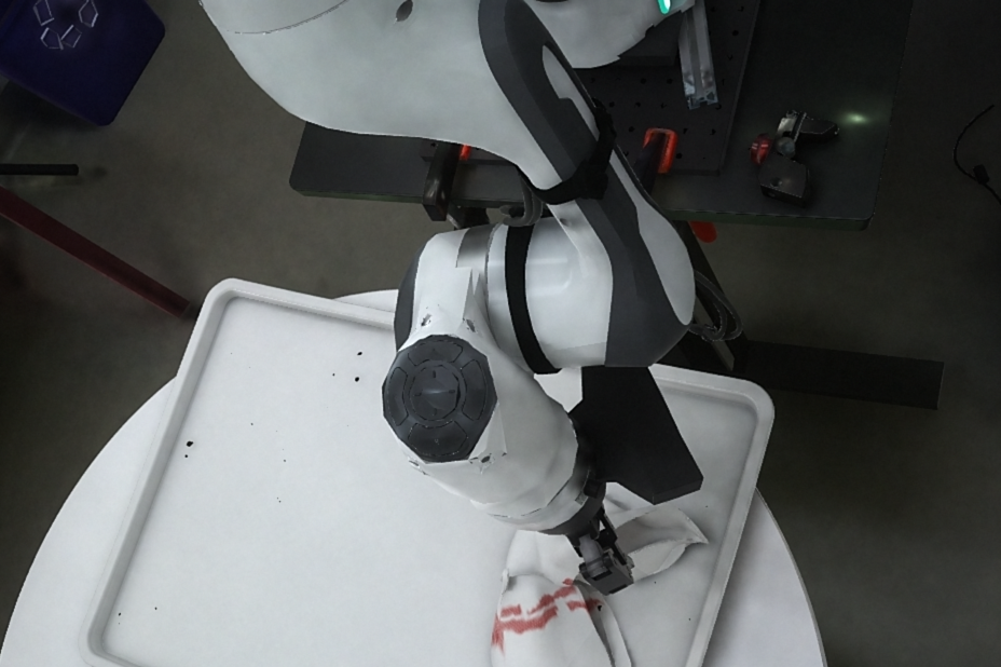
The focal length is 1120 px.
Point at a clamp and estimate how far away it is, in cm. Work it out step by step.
Location: (783, 177)
Endpoints: (768, 197), (805, 114)
Apparent span = √((805 − 768)² + (197 − 114)²) = 91 px
Real span ≈ 7.8 cm
Distance from the camera = focal length × real span ÷ apparent span = 1120 × 7.8 ÷ 91 = 96.0 cm
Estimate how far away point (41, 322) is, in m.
2.418
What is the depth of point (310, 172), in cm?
119.5
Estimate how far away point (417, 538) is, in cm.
110.5
